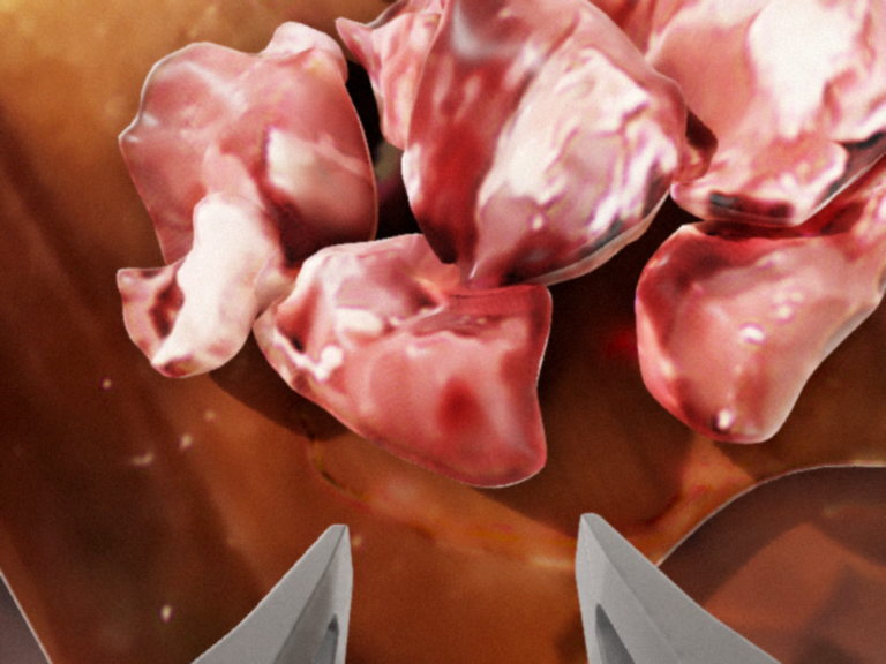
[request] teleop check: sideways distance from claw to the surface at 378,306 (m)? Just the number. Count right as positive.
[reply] -0.018
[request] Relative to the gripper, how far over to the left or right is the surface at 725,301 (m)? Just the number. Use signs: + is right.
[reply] 0.051
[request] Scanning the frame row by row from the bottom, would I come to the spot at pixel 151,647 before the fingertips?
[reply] yes
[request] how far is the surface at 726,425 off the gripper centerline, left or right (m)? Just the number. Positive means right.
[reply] 0.051
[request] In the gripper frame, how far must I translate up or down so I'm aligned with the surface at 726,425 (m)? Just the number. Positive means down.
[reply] -0.017
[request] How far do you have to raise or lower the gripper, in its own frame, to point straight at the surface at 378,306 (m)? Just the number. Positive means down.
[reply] -0.033
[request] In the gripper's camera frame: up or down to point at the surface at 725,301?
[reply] up
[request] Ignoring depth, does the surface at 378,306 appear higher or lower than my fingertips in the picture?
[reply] higher
